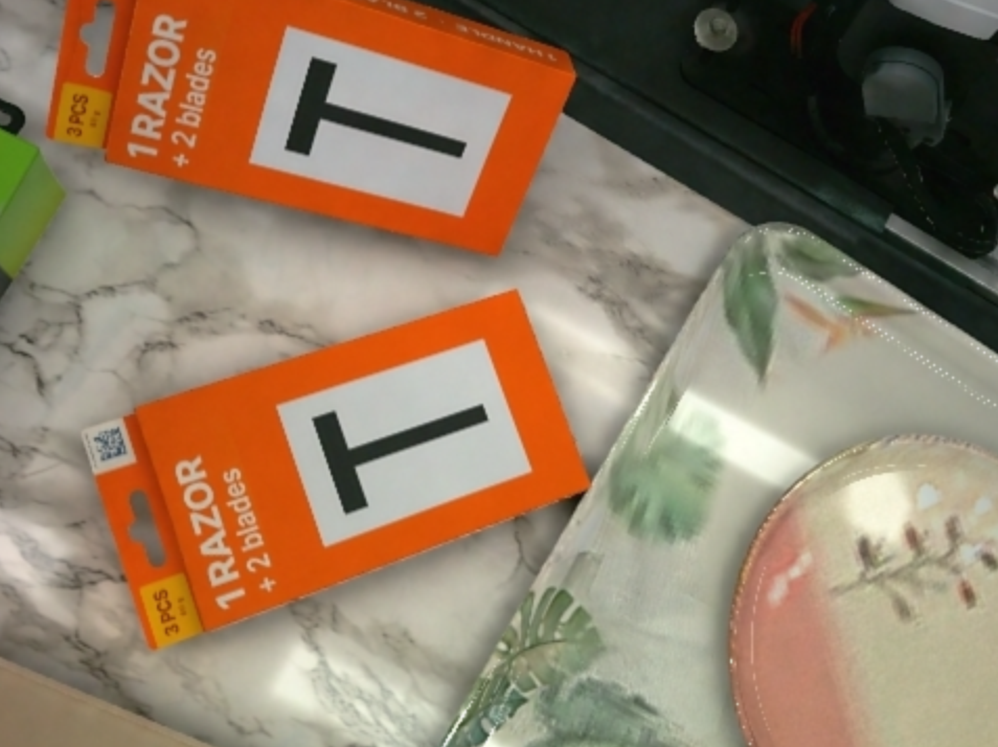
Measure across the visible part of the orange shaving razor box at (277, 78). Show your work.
Physical span ≈ 19.9 cm
Opposite edges: (65, 25), (545, 145)
Apparent span = √((545 − 65)² + (145 − 25)²) = 495 px
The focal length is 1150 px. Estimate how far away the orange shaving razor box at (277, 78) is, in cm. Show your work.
Distance from the camera = focal length × physical span ÷ apparent span = 1150 × 19.9 ÷ 495 = 46.2 cm
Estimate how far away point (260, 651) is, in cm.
50.4
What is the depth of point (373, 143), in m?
0.503
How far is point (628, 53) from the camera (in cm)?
60.6
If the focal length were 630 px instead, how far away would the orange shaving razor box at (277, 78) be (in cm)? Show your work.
Distance from the camera = focal length × physical span ÷ apparent span = 630 × 19.9 ÷ 495 = 25.3 cm
